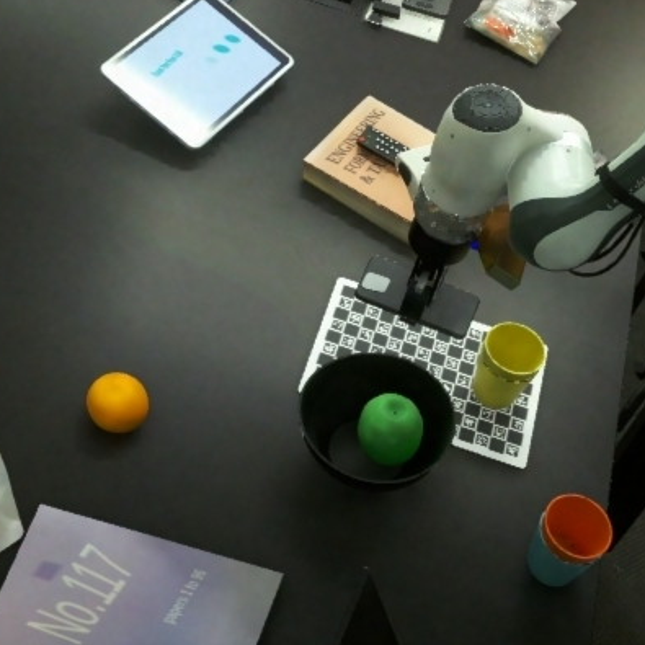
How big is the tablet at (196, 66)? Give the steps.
Physical size ≈ 19.5 cm
Endpoints: (157, 23), (239, 114)
Apparent size = √((239 − 157)² + (114 − 23)²) = 122 px
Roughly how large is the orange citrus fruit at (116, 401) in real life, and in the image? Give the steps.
Physical size ≈ 7.3 cm
Endpoints: (96, 381), (139, 424)
Apparent size = √((139 − 96)² + (424 − 381)²) = 61 px
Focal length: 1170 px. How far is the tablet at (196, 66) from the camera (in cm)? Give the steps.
Distance = focal length × physical size / apparent size = 1170 × 19.5 / 122 = 187.0 cm
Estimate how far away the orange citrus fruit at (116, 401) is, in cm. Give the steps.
Distance = focal length × physical size / apparent size = 1170 × 7.3 / 61 = 140.0 cm
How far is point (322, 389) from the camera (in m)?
1.42
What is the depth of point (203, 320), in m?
1.53
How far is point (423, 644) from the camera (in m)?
1.30
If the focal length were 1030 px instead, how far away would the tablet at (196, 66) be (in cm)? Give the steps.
Distance = focal length × physical size / apparent size = 1030 × 19.5 / 122 = 164.6 cm
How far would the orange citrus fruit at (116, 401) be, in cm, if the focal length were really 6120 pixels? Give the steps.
Distance = focal length × physical size / apparent size = 6120 × 7.3 / 61 = 732.4 cm
